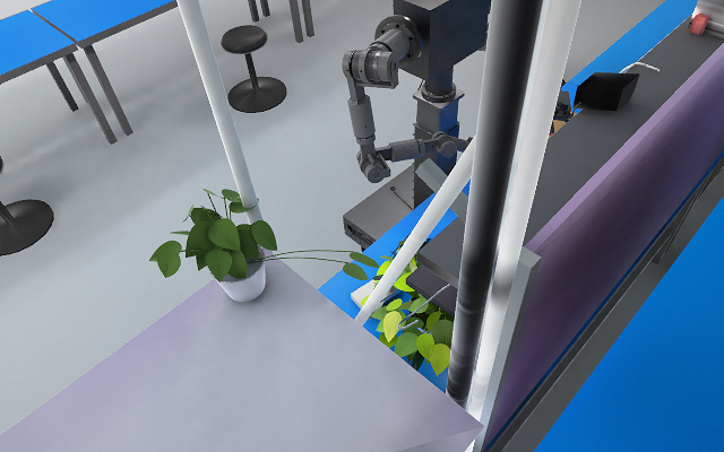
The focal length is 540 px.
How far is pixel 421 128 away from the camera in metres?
2.195

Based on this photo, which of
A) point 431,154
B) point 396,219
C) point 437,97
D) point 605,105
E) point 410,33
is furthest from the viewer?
point 396,219

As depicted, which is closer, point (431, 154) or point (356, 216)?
point (431, 154)

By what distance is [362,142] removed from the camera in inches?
69.87

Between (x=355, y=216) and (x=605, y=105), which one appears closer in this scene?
(x=605, y=105)

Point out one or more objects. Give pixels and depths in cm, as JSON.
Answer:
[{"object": "plant", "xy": [232, 266], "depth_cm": 122.5}]

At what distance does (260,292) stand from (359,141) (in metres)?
0.691

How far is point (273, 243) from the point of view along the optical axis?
1256 mm

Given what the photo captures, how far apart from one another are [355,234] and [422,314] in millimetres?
1065

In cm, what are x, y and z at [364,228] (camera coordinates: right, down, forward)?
(1.4, 1.4, 262.1)

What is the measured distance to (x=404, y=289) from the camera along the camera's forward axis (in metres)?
1.626

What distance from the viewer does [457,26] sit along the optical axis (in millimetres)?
1825

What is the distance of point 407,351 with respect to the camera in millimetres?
1540

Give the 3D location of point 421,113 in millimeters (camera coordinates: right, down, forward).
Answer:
(238, -451, 2148)

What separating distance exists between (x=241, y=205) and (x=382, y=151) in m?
0.748

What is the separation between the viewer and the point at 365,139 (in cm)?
176.5

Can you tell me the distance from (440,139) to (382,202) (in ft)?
2.741

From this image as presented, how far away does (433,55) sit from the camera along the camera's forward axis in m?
1.815
